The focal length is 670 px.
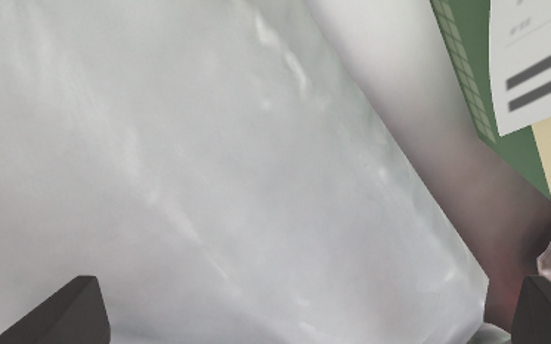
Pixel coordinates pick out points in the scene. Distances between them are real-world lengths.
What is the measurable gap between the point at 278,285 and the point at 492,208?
0.13 meters

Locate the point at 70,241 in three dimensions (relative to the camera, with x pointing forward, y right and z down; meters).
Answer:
(0.191, -0.057, 0.019)

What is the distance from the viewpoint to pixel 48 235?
0.19 metres

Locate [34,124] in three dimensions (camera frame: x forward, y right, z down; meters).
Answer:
(0.179, -0.062, -0.012)

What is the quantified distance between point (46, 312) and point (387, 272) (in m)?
0.18

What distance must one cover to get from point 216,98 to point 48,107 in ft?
0.15

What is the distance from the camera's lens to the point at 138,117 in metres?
0.18

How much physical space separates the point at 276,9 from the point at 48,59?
0.212ft

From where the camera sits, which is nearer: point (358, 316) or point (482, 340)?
point (358, 316)

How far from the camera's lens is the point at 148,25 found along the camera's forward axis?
18.0cm

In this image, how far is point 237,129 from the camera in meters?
0.20

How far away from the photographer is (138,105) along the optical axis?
18.3 cm

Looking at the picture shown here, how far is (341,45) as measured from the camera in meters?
0.23

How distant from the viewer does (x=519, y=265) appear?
32.9cm

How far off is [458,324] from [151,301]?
5.98 inches

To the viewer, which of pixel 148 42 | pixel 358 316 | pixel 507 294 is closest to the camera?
pixel 148 42

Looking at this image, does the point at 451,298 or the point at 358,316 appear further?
the point at 451,298

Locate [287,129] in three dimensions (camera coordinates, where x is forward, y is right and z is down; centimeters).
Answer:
(20.6, 0.4, -1.3)

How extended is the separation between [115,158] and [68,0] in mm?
42

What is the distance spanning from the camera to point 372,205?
9.40 inches

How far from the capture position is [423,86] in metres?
0.26

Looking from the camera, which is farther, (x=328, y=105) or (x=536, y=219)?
(x=536, y=219)

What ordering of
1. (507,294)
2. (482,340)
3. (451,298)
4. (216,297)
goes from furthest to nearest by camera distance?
1. (507,294)
2. (482,340)
3. (451,298)
4. (216,297)
